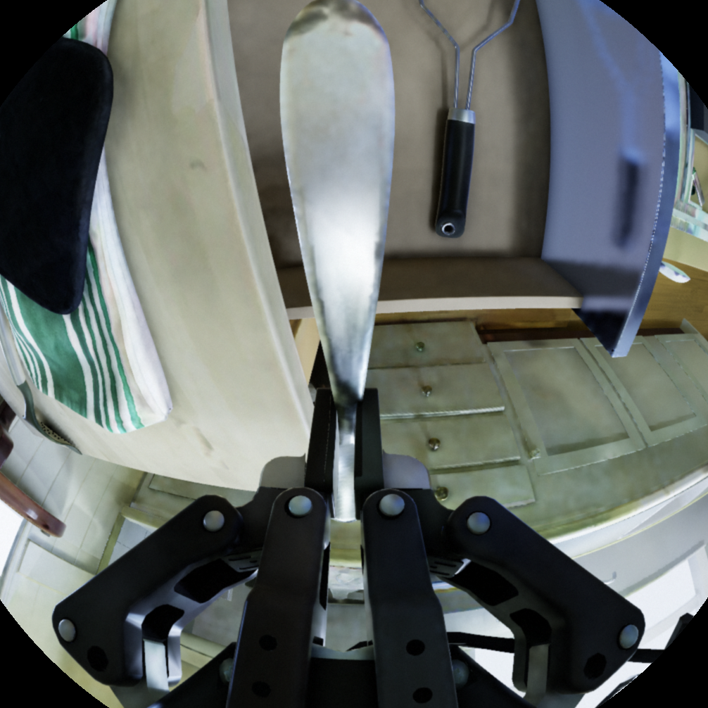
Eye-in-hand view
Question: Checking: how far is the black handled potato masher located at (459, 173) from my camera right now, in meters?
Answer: 0.214 meters

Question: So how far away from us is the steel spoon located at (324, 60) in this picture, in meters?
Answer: 0.034 meters

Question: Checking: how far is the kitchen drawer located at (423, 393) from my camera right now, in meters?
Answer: 0.874 meters

